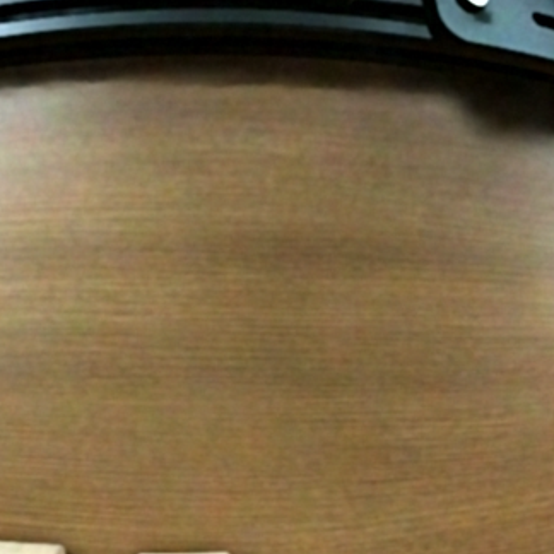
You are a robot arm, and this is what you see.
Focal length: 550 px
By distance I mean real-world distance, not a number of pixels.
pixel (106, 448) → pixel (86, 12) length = 140 mm.
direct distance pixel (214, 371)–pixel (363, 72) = 113 mm.
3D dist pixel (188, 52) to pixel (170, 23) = 18 mm.
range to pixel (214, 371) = 162 mm.
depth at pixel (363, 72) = 181 mm.
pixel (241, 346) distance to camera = 164 mm.
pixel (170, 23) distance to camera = 153 mm.
